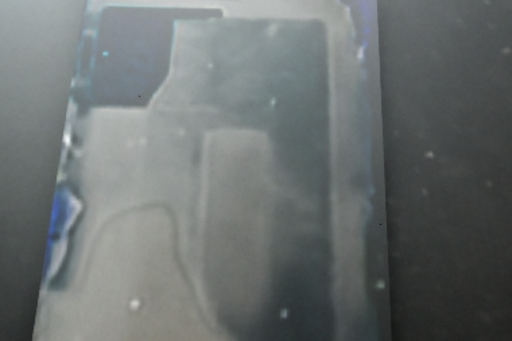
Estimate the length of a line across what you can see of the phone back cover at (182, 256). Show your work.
Real span: about 7.1 cm
Edge pixels: (44, 256), (387, 256)
Span in pixels = 387 - 44 = 343 px
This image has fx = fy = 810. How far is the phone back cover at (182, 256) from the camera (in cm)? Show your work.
Depth = focal length * real span / span in pixels = 810 * 7.1 / 343 = 16.8 cm
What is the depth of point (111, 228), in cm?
17.3
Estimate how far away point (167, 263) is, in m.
0.168
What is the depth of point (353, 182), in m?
0.174
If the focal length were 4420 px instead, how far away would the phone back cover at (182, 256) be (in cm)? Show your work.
Depth = focal length * real span / span in pixels = 4420 * 7.1 / 343 = 91.5 cm
